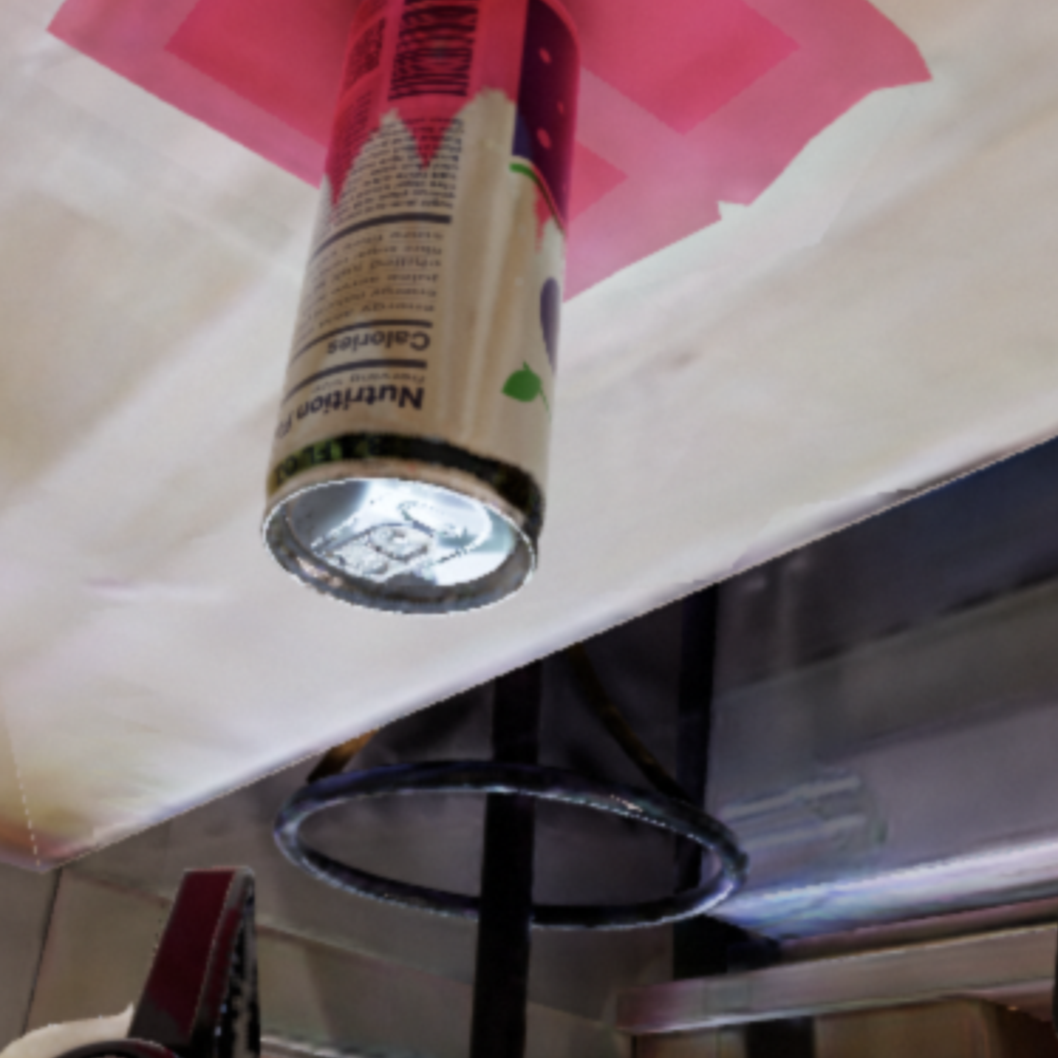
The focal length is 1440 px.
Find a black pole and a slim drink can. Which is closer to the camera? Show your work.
Black pole: pixel (504, 810), depth ~ 99.5 cm
Slim drink can: pixel (437, 323), depth ~ 25.9 cm
Compare the depths: 25.9 < 99.5
Closer: slim drink can
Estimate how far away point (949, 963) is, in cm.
104.8
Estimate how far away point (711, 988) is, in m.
1.222
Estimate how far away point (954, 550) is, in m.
1.120
